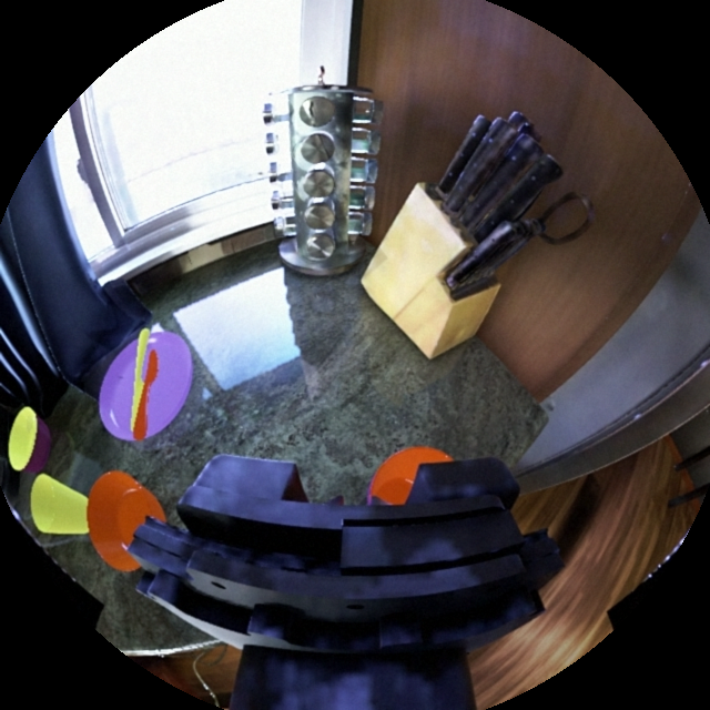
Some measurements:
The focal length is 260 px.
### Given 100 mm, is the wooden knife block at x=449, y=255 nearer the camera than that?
No

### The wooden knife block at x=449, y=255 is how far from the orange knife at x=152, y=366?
435 mm

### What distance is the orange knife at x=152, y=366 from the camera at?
318 mm

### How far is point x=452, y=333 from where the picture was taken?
336 mm

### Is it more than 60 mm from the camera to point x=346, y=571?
No

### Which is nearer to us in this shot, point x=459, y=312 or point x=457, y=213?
Point x=457, y=213

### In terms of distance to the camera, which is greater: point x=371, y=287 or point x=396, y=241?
Point x=371, y=287

